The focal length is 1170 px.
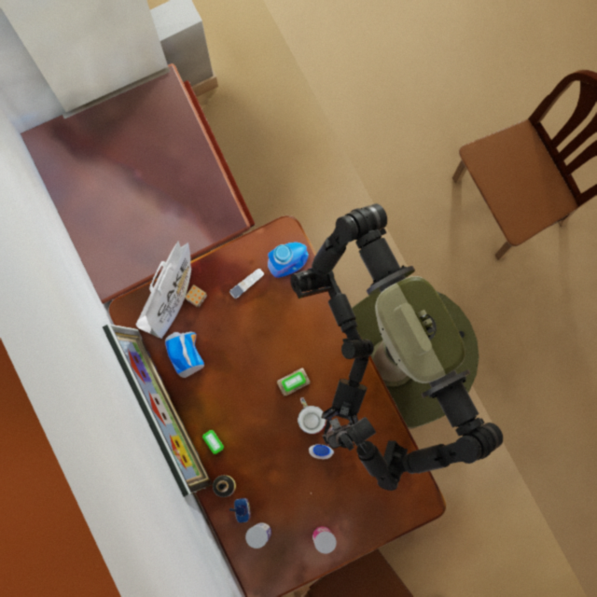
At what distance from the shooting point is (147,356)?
13.657 ft

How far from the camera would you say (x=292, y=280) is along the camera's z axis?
391.4 centimetres

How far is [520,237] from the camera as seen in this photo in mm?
4626

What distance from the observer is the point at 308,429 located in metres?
4.135

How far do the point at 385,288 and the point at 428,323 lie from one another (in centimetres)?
25.9

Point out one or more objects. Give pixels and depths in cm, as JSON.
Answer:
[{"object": "chair", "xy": [526, 192], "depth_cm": 465.3}, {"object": "white gift bag", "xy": [171, 291], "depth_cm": 397.4}, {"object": "blue tissue pack", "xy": [173, 343], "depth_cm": 412.6}]

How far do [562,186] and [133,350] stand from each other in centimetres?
183.7

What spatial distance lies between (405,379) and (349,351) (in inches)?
33.12

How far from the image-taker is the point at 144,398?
12.496 ft

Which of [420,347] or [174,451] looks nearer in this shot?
[420,347]

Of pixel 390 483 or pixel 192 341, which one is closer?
pixel 390 483

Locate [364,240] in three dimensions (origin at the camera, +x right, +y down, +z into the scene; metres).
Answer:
(0.206, -0.182, 3.657)

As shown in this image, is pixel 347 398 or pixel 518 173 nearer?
pixel 347 398

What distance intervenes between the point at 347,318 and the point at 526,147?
1.282 metres

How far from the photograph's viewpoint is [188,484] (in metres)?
3.820

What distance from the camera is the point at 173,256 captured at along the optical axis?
13.504ft

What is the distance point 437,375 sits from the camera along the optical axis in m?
3.535

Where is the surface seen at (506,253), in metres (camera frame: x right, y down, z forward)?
(0.874, -0.191, 4.924)
